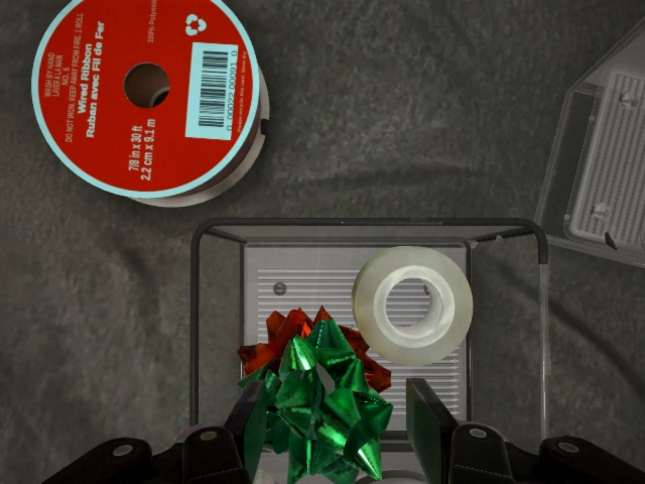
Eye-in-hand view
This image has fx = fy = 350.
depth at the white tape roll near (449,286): 6 inches
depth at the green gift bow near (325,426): 5 inches
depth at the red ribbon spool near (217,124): 6 inches
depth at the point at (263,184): 7 inches
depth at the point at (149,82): 7 inches
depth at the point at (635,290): 7 inches
